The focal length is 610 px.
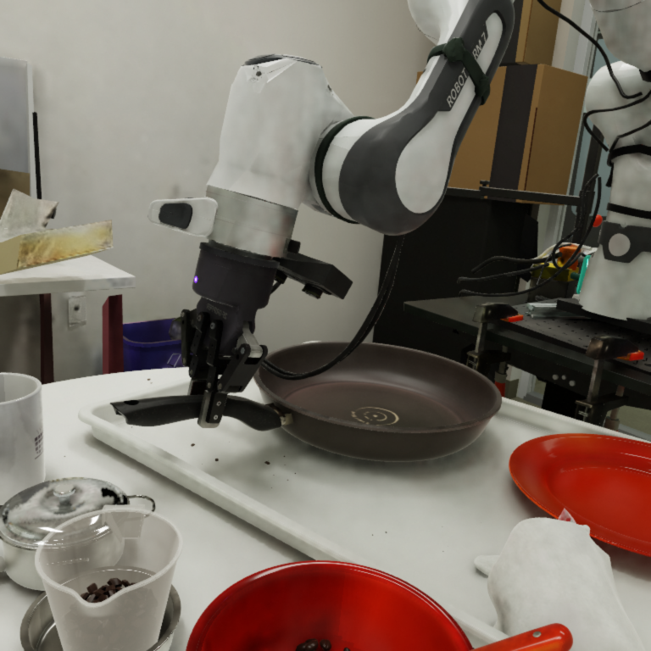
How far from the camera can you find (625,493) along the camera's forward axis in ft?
2.122

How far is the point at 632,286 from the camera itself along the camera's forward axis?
0.926 m

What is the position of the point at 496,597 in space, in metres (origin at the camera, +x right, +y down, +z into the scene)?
(0.118, 0.187, 0.423)

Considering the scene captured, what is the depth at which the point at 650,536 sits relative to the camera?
569 millimetres

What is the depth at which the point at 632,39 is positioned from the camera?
2.622 ft

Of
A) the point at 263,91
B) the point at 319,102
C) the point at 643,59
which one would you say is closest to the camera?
the point at 263,91

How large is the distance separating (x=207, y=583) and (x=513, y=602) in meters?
0.226

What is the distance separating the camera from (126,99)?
2152 mm

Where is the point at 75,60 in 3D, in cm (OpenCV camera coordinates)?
(-82.4, -87.1, 201.8)

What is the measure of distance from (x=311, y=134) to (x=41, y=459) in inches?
15.47

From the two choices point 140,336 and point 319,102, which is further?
point 140,336

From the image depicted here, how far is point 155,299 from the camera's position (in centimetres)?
241.2

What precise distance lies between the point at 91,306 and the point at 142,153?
0.592 metres

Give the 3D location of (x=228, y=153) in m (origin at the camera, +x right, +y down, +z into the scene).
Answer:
(-0.086, -0.153, 0.544)

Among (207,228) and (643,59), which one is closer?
(207,228)

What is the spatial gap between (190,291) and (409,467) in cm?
195.5

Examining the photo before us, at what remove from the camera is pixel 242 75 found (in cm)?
53.8

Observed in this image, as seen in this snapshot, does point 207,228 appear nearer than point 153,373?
Yes

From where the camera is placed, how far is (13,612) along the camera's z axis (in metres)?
0.428

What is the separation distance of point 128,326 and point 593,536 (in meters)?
2.035

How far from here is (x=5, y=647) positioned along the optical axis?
0.399m

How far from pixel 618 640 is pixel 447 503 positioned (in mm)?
250

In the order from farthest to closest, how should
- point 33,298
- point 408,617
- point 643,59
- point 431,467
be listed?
point 33,298 → point 643,59 → point 431,467 → point 408,617
